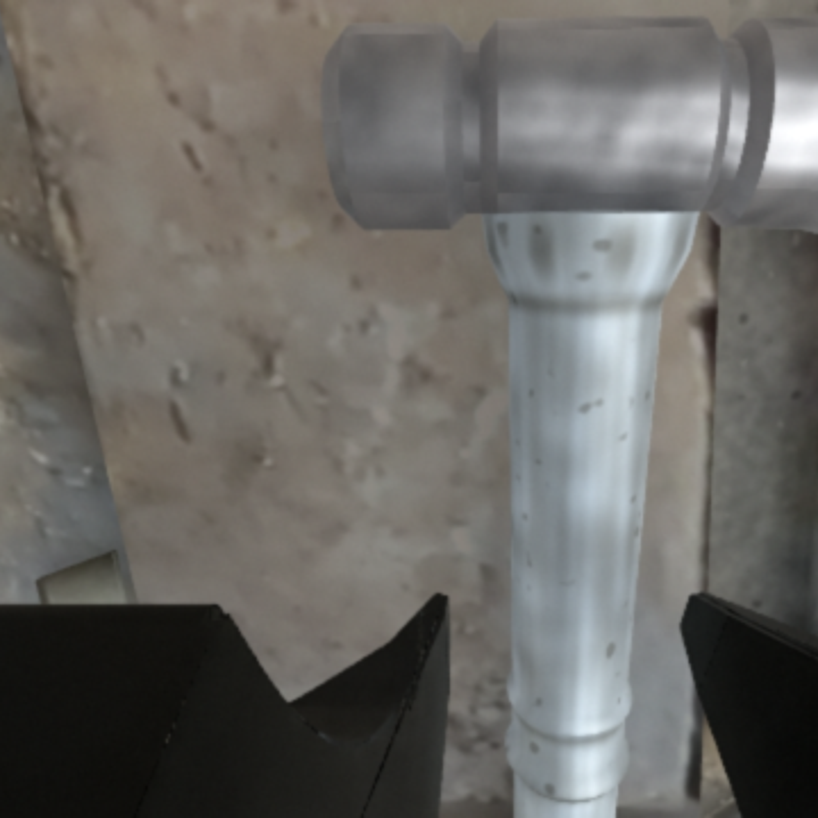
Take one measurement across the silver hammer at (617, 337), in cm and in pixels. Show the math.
True span ≈ 14.8 cm
Edge pixels: (607, 16), (629, 706)
Apparent span = sqrt((629 - 607)^2 + (706 - 16)^2) = 690 px
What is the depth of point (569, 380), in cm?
12.3
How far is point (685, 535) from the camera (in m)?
0.167
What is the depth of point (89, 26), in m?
0.137
